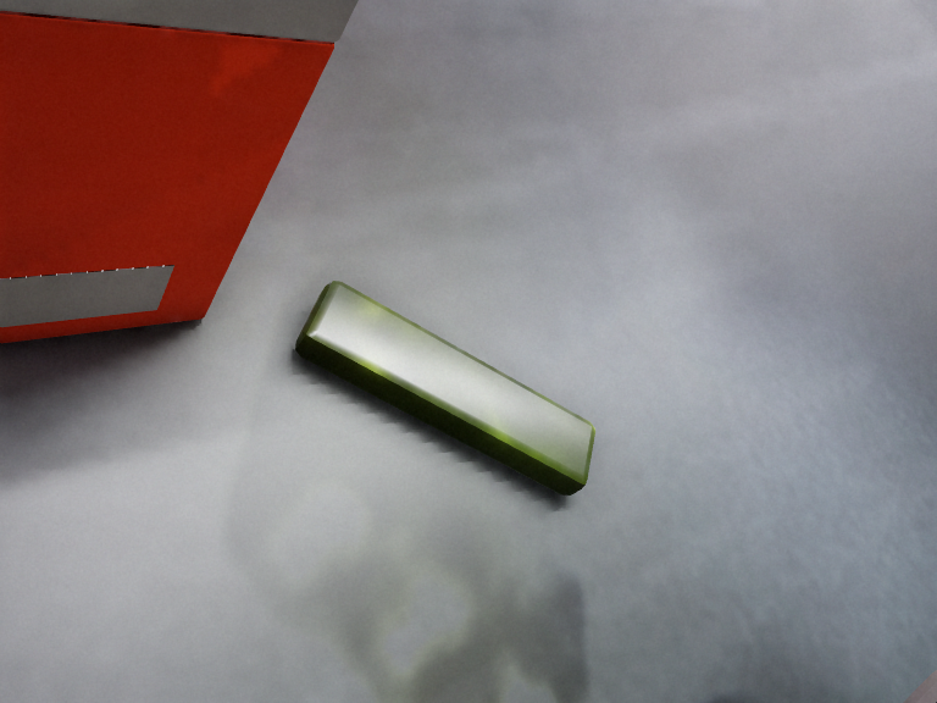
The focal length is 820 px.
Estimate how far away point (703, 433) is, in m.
0.266
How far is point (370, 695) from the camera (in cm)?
17.3
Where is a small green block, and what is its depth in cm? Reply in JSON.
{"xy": [391, 348], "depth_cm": 20.6}
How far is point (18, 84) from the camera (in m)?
0.113
